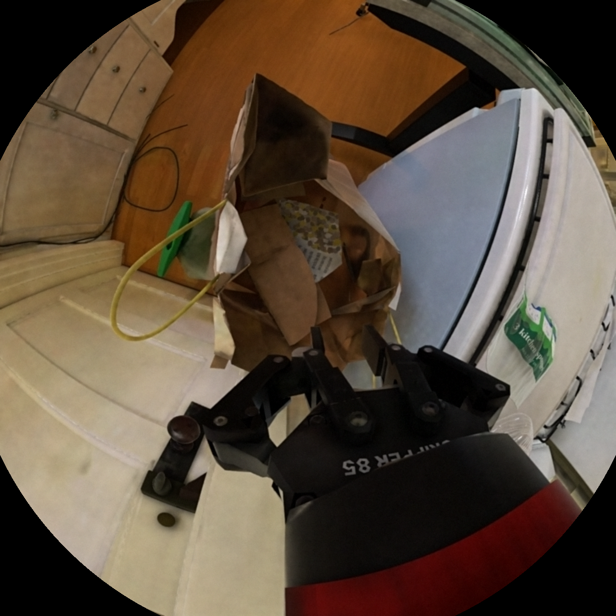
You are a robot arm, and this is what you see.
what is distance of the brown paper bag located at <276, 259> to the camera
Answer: 31.4 centimeters.
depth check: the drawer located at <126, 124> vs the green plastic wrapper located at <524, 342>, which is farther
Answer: The drawer.
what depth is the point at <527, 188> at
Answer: 14.1 centimeters.
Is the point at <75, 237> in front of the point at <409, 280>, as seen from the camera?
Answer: No.
